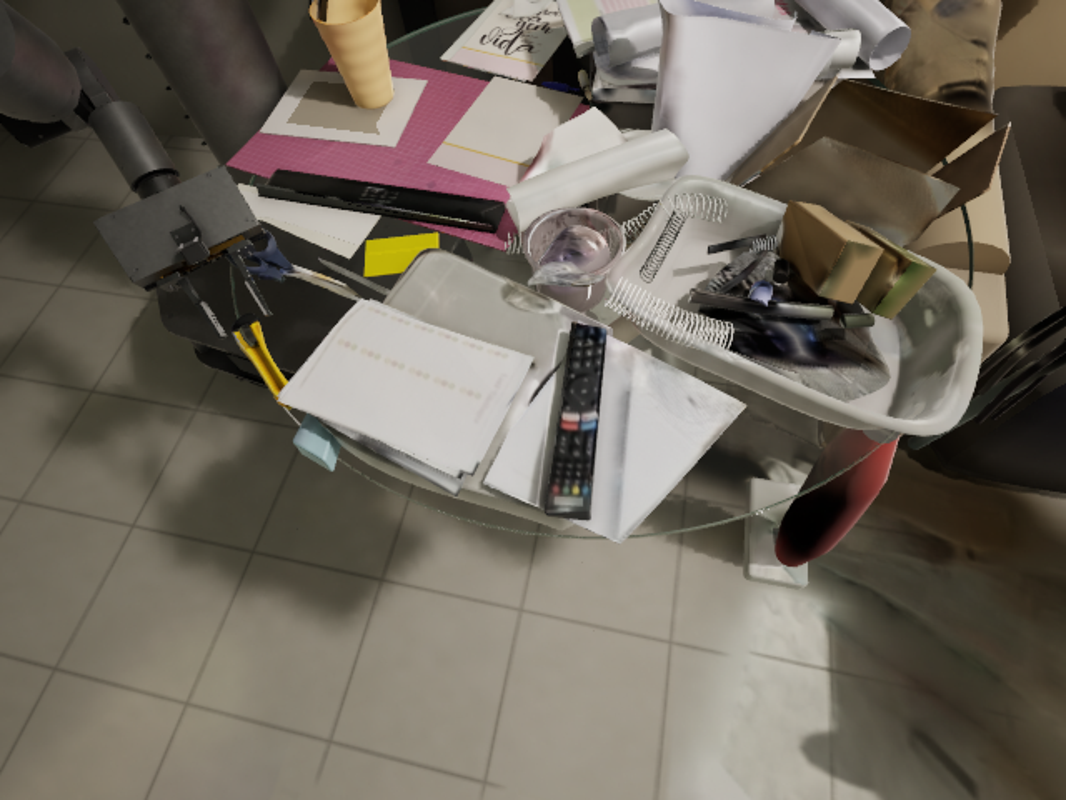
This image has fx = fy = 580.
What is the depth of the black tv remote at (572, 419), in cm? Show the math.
Physical size ≈ 3.7 cm
Opposite edges: (558, 418), (597, 423)
Size in the image = √((597 - 558)² + (423 - 418)²) = 39 px
Depth = focal length · physical size / size in the image = 580 · 3.7 / 39 = 55.0 cm
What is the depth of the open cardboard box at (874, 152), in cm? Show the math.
Physical size ≈ 21.9 cm
Opposite edges: (784, 120), (985, 193)
Size in the image = √((985 - 784)² + (193 - 120)²) = 214 px
Depth = focal length · physical size / size in the image = 580 · 21.9 / 214 = 59.4 cm
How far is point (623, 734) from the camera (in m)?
1.11
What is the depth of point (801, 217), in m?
0.61
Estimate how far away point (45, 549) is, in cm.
135.6
